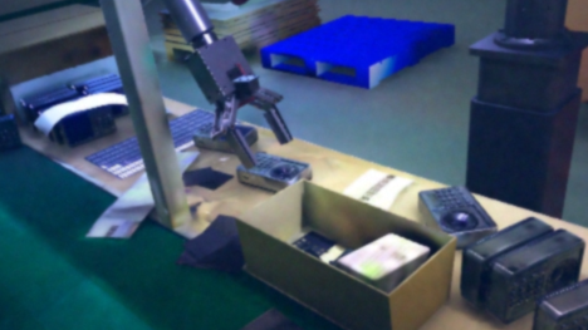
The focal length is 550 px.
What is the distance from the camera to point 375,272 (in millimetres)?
564

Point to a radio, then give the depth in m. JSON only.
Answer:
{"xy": [511, 299], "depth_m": 0.578}

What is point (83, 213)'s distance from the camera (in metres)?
0.878

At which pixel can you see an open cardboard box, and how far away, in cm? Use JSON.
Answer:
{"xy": [310, 201], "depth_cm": 75.3}

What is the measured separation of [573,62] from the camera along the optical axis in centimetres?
105.4

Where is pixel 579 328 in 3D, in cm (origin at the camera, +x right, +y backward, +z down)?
(26.4, -52.7, 15.1)

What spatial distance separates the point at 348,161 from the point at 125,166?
1.358 feet

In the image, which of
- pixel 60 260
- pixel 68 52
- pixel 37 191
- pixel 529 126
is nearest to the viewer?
pixel 60 260

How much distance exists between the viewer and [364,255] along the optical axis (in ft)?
1.916

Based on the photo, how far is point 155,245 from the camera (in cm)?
78.2

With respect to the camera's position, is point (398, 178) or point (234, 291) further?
point (398, 178)

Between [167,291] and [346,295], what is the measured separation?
0.790ft

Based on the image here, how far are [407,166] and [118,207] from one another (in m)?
1.839

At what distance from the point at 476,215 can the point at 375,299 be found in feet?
0.823

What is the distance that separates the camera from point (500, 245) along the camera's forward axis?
0.605 m

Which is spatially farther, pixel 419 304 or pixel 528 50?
pixel 528 50

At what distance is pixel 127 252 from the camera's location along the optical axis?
771mm

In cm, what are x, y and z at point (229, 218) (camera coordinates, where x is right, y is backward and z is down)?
(-9.7, -82.5, 8.1)

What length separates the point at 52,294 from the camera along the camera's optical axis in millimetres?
703
